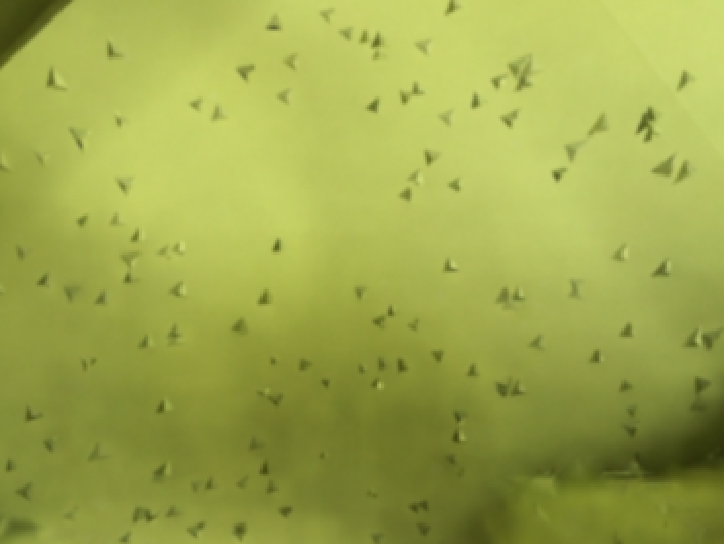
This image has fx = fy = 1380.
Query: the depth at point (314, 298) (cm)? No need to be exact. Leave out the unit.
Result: 8
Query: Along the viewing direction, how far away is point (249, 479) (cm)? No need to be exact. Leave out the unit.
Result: 8
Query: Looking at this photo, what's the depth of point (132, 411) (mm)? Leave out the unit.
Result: 80
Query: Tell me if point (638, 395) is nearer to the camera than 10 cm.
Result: Yes
